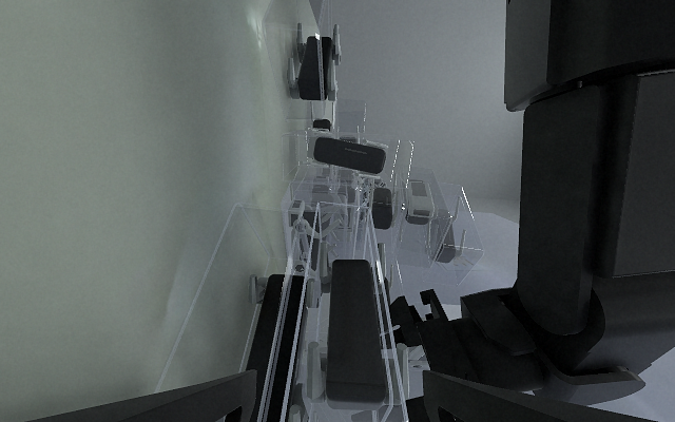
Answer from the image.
<question>Tell me how far into the scene the dog tray located at [303, 66] sits, measured from the camera. Reply in plain English.</question>
<answer>223 mm from the camera.</answer>
<question>Looking at this photo, what's the depth of the toy located at [312, 159]? Reply in plain English.</question>
<answer>Around 264 mm.</answer>
<question>Order pixel [500, 325] and pixel [437, 396] by distance to the camera: which is closest? Reply in plain English.</question>
<answer>Pixel [437, 396].</answer>
<question>Camera-to-pixel [564, 356] range? Reply in plain English.</question>
<answer>I'd say 146 mm.</answer>
<question>Estimate, in the real 3D scene, the distance from the toy located at [312, 159] to pixel [543, 296]. Reply in plain English.</question>
<answer>Somewhere around 240 mm.</answer>
<question>What depth does the camera see pixel [543, 296] at? Reply in plain English.</question>
<answer>146 mm, roughly.</answer>
<question>With pixel [41, 419] as zero, what's the depth of pixel [645, 108]? Reply in plain English.</question>
<answer>Approximately 57 mm.</answer>
